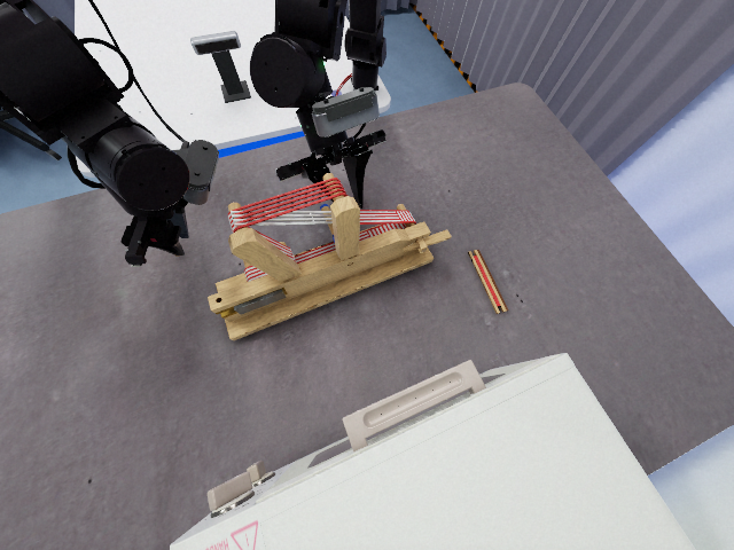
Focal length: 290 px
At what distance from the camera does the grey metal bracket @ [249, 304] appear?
41.2 cm
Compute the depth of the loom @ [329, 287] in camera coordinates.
48.1 cm
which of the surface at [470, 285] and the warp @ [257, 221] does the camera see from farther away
the surface at [470, 285]
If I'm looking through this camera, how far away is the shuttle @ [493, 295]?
49.6 cm
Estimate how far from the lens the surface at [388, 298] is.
49.4 cm
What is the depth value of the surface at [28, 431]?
39.8 cm
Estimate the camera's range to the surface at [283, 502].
21.5 cm
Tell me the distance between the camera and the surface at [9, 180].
146.4 cm
